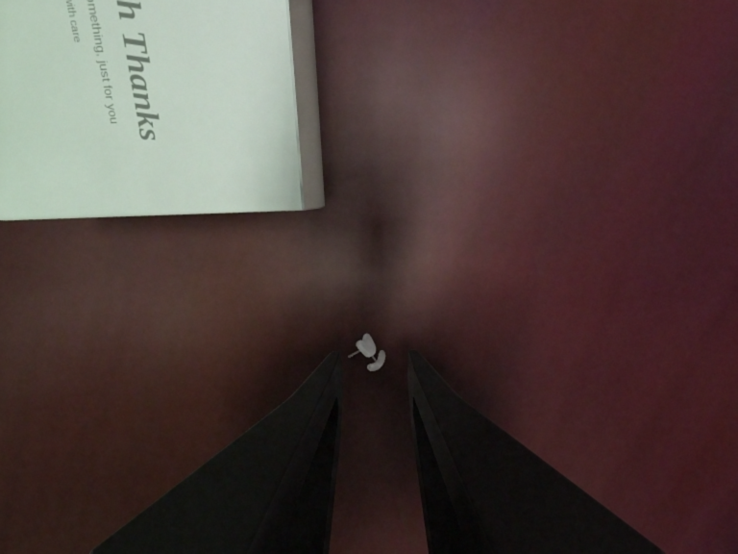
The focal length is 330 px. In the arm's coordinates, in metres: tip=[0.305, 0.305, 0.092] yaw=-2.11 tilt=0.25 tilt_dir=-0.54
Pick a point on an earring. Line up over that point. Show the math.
Earring: pixel (364, 347)
Where the gripper would land: (375, 347)
Gap right in the picture ≈ -0.005 m
Gap up in the picture ≈ 0.002 m
Picture right, in the arm's axes = (cos(yaw), sin(yaw)) = (cos(-2.11), sin(-2.11)) = (-0.513, -0.858)
Picture up, in the arm's axes = (-sin(yaw), cos(yaw)) = (0.858, -0.513)
Move = gap right * picture right + gap up * picture up = -0.005 * (-0.513, -0.858) + 0.002 * (0.858, -0.513) = (0.004, 0.003) m
Target = tip + move = (0.305, 0.305) + (0.004, 0.003) = (0.309, 0.308) m
Distance to move = sqrt(0.004^2 + 0.003^2) = 0.005 m
Lined up to begin with (within 0.02 m)? 0.005 < 0.02, so yes
